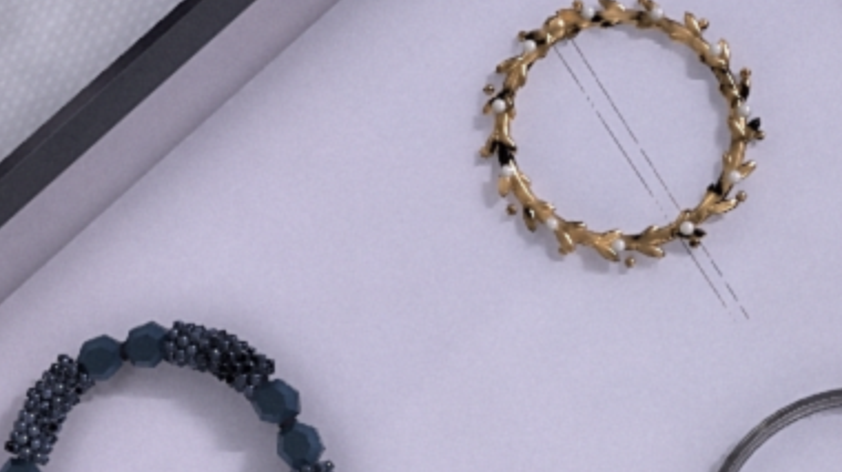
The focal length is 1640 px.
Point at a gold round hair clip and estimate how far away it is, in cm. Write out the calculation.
Position in the image: (650, 242)
Endpoints: (489, 136), (759, 121)
Apparent size = sqrt((759 - 489)^2 + (136 - 121)^2) = 270 px
Real size ≈ 4.4 cm
Depth = focal length * real size / apparent size = 1640 * 4.4 / 270 = 26.7 cm
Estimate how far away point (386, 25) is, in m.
0.277
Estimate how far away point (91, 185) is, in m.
0.261
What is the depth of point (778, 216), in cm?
26.3
